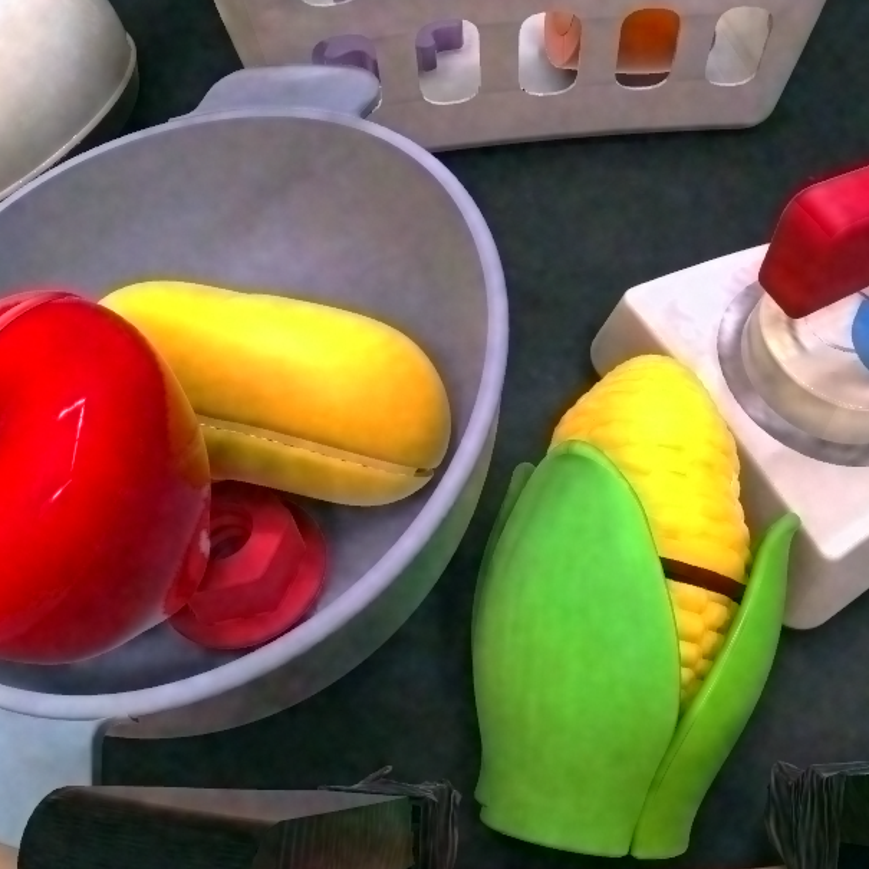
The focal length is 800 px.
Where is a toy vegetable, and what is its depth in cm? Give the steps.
Pixel: (552, 681)
Edges: (576, 439), (576, 853)
Size in the image = 853 - 439 = 414 px
Real size: about 5.7 cm
Depth = focal length * real size / size in the image = 800 * 5.7 / 414 = 11.0 cm
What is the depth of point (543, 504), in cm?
11.1
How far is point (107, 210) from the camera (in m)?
0.151
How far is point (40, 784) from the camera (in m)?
0.083
